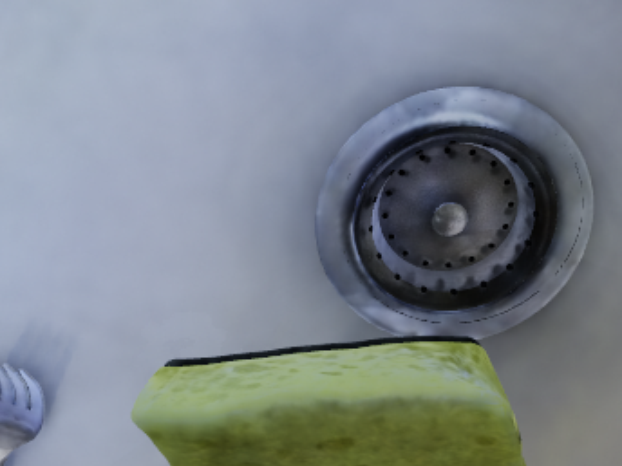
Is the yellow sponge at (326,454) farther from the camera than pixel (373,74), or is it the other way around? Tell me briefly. I'd go with pixel (373,74).
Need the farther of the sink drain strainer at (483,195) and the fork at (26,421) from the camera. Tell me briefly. Farther: the fork
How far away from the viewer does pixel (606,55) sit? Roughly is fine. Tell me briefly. It's 7 inches away.
